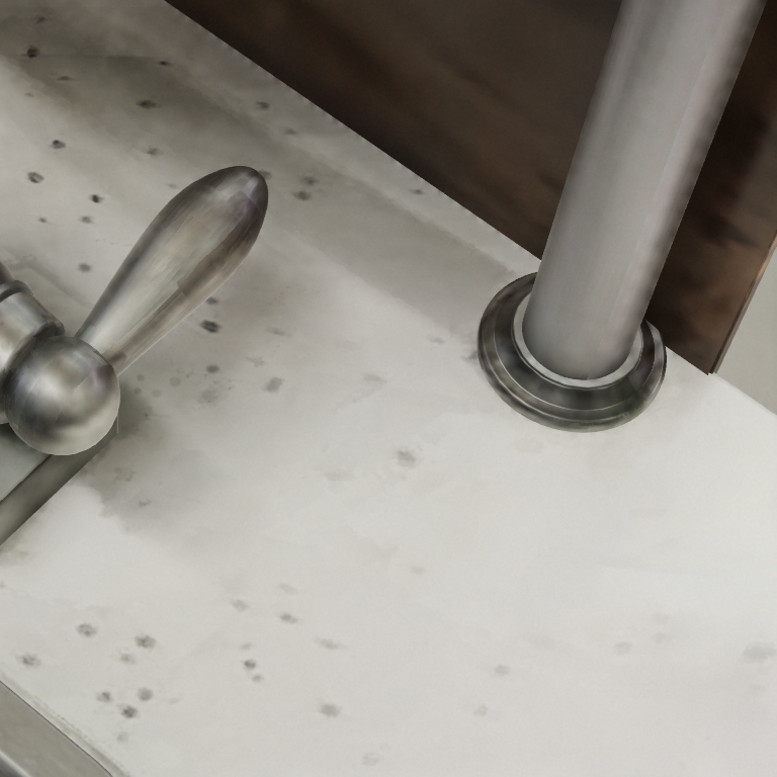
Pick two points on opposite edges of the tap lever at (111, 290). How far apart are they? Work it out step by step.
True size ≈ 6.9 cm
Opposite edges: (7, 422), (201, 178)
Apparent size = √((201 − 7)² + (422 − 178)²) = 312 px
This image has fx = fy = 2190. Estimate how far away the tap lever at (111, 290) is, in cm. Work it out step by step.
Distance from the camera = focal length × true size / apparent size = 2190 × 6.9 / 312 = 48.4 cm
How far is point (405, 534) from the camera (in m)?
0.504
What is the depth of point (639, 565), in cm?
50.5
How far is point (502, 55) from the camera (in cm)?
51.1
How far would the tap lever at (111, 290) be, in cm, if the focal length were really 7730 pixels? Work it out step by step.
Distance from the camera = focal length × true size / apparent size = 7730 × 6.9 / 312 = 171.0 cm
